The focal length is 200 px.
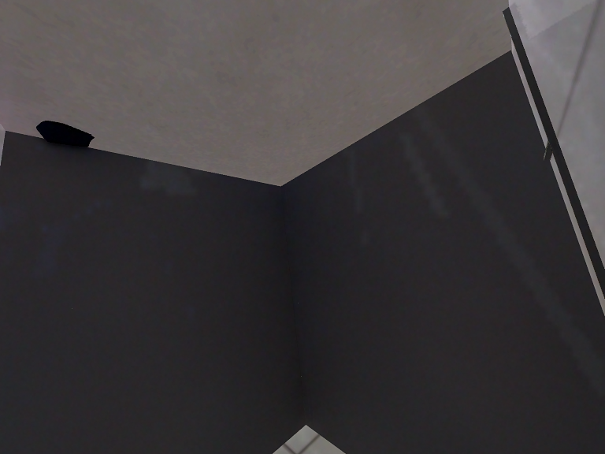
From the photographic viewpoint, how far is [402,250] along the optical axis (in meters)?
0.420

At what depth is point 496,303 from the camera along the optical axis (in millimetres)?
314

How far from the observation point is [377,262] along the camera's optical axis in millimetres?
459

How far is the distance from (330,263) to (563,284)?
0.396 meters

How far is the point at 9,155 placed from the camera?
345 mm

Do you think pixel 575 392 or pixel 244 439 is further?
pixel 244 439

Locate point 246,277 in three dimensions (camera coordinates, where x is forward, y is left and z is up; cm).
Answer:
(58.1, 16.1, -14.3)

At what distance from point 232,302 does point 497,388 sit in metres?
0.538

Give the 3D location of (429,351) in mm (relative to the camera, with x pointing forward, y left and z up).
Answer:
(379, -237, -232)

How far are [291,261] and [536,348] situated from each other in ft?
1.773

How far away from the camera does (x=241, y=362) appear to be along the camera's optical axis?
52.5cm

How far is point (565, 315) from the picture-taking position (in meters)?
0.266

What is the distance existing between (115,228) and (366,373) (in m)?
0.631

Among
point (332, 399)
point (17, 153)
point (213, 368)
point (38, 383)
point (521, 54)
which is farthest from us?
point (332, 399)

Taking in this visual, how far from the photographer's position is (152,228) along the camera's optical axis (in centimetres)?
45.7

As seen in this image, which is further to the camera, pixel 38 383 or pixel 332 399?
pixel 332 399

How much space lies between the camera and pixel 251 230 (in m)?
0.623

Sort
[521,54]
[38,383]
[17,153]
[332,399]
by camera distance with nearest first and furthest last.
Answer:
1. [521,54]
2. [38,383]
3. [17,153]
4. [332,399]

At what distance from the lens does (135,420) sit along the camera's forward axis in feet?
1.243

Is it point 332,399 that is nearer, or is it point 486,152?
point 486,152

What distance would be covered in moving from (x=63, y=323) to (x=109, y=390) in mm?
145

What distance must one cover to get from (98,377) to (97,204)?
0.319m

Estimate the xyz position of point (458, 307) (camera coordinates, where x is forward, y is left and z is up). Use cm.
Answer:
(34.9, -26.8, -13.7)
